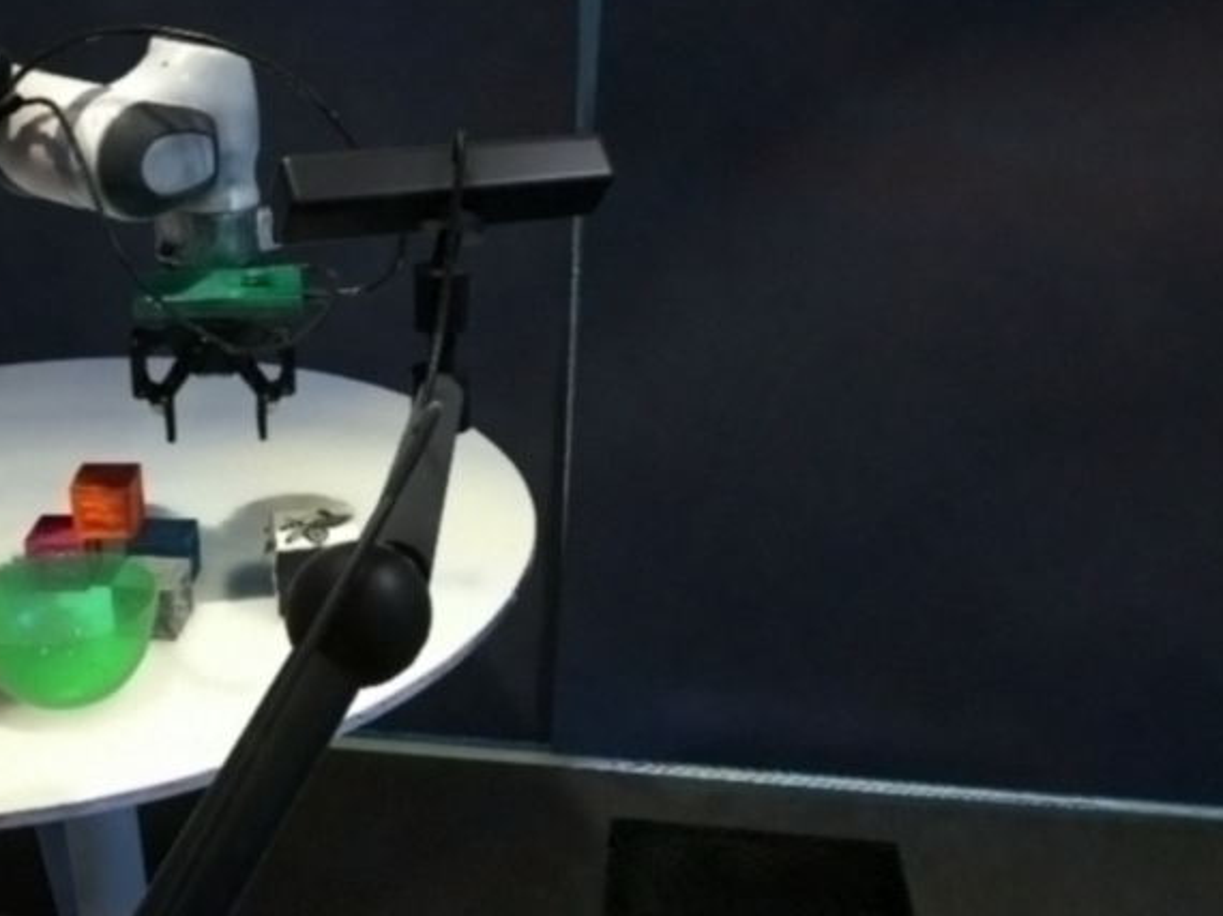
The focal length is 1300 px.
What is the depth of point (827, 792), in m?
2.146
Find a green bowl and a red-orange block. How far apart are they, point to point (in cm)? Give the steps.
Green bowl: pixel (28, 636), depth ≈ 109.3 cm
Red-orange block: pixel (104, 505), depth ≈ 118.6 cm
Gap across the image ≈ 11.1 cm
Depth gap = 118.6 − 109.3 = 9.3 cm
Straight-line distance = √(gap across the image² + depth gap²) = √(11.1² + 9.3²) = 14.5 cm
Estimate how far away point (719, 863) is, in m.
1.979
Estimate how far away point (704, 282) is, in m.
1.836
